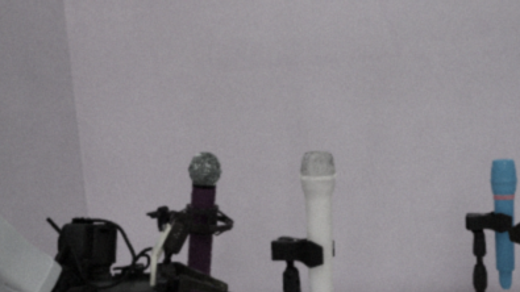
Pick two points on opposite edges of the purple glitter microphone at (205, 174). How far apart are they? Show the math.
True span ≈ 8.8 cm
Endpoints: (205, 152), (205, 209)
Span in the image = 209 - 152 = 57 px
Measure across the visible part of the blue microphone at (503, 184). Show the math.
True span ≈ 9.5 cm
Endpoints: (503, 159), (503, 212)
Span in the image = 212 - 159 = 53 px
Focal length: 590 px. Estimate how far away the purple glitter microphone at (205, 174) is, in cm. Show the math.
Distance from the camera = focal length * true span / span in the image = 590 * 8.8 / 57 = 91.1 cm
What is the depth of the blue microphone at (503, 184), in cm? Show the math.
Distance from the camera = focal length * true span / span in the image = 590 * 9.5 / 53 = 105.8 cm
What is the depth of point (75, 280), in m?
0.696
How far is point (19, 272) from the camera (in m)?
0.625
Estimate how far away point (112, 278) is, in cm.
76.2
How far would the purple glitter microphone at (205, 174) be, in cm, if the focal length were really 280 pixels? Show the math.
Distance from the camera = focal length * true span / span in the image = 280 * 8.8 / 57 = 43.2 cm
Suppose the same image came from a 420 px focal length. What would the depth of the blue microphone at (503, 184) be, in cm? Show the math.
Distance from the camera = focal length * true span / span in the image = 420 * 9.5 / 53 = 75.3 cm
